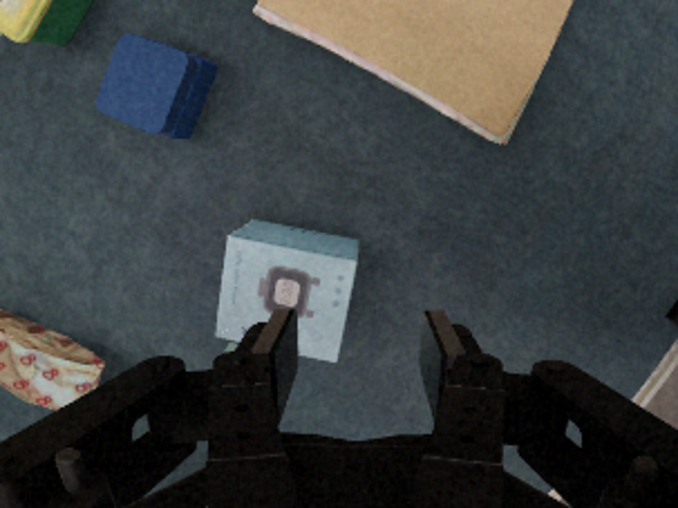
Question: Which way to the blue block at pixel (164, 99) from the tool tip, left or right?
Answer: left

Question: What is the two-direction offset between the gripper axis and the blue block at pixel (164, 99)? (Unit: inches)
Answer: Move the gripper 5.1in left and 3.7in up.

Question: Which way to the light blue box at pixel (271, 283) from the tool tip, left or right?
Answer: left

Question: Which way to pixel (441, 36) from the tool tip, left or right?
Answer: right

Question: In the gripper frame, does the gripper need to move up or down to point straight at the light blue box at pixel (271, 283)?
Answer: You'd move down.

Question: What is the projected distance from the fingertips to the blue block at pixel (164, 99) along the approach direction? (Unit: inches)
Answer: Roughly 6.1in ahead of the tips.

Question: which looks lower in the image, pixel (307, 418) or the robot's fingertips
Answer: In the image, pixel (307, 418) appears lower than the robot's fingertips.

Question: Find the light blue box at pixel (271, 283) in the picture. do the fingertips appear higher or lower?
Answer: The fingertips are lower in the picture.

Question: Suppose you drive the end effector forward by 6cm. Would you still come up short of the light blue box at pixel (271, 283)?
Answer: Yes.

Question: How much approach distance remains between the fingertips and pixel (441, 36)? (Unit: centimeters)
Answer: 20.1cm along the approach axis.

